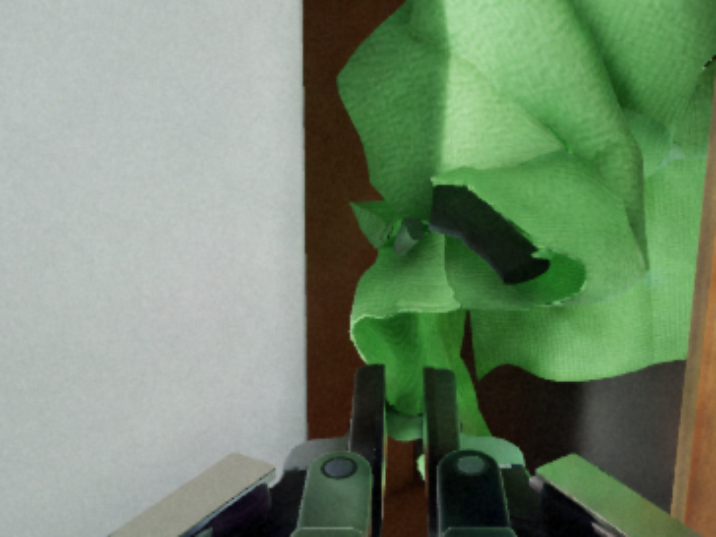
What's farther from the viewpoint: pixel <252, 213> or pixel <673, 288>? pixel <673, 288>
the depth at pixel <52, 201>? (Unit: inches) 6.0 in
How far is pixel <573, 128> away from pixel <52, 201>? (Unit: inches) 4.9 in
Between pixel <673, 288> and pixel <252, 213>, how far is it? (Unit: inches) 7.7 in
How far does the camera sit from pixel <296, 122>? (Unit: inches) 7.1 in
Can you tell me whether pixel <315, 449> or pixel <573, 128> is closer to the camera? pixel <315, 449>
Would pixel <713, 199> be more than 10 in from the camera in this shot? no
